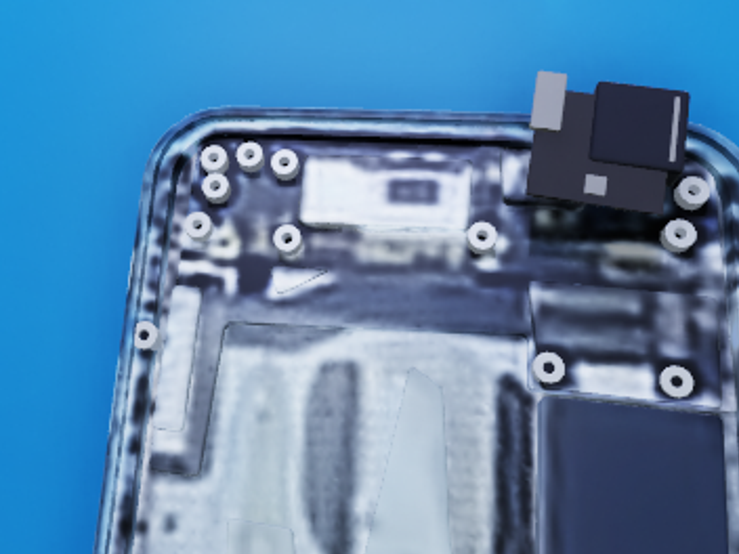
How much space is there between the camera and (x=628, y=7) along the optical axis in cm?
11.9

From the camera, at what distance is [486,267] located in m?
0.109

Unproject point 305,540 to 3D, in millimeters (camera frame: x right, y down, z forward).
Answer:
(-7, 27, 104)

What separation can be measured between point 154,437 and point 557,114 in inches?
2.13

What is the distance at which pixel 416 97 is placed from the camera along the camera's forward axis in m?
0.117

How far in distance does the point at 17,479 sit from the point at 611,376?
64mm

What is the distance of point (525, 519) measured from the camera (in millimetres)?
104

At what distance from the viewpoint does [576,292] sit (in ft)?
0.351

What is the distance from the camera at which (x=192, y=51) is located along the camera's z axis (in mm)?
119

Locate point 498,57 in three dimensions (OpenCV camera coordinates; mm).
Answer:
(15, -26, 118)

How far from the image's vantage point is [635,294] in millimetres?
107

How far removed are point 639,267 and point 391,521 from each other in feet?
0.121

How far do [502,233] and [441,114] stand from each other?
1.5cm

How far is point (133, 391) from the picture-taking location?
106mm

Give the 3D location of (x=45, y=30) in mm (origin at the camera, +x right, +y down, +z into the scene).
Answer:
(-42, -32, 121)

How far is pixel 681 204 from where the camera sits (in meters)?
0.110
